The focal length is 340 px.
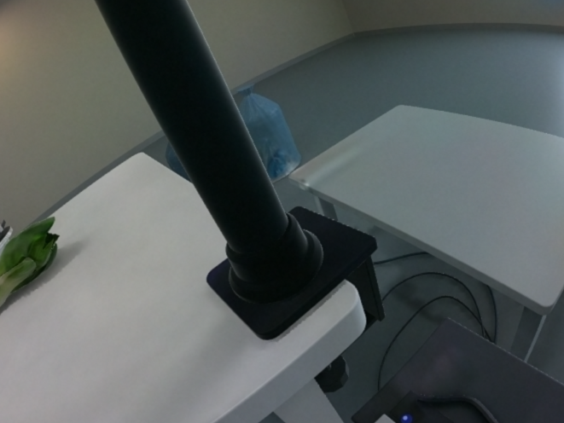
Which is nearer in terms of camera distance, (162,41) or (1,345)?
(162,41)

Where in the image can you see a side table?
(419, 180)

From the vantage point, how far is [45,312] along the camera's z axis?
10.43 inches

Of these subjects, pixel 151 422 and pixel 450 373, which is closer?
pixel 151 422

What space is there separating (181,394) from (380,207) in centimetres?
65.9

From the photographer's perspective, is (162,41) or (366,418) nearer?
(162,41)

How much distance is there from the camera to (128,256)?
290 mm

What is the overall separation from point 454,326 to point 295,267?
431 mm

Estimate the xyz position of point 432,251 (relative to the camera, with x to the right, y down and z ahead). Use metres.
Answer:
(0.289, 0.074, 0.596)

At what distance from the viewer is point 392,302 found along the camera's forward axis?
1017 mm

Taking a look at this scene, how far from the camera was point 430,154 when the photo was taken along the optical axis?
2.742ft

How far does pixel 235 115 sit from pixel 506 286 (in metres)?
0.53

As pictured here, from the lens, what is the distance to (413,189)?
746 millimetres

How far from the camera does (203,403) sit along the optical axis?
5.57 inches

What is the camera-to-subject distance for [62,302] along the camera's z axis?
0.27 m

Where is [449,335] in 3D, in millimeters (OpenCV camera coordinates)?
(267, 194, 461)

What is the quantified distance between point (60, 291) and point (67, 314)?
2.21 inches

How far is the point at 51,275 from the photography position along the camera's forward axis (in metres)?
0.33
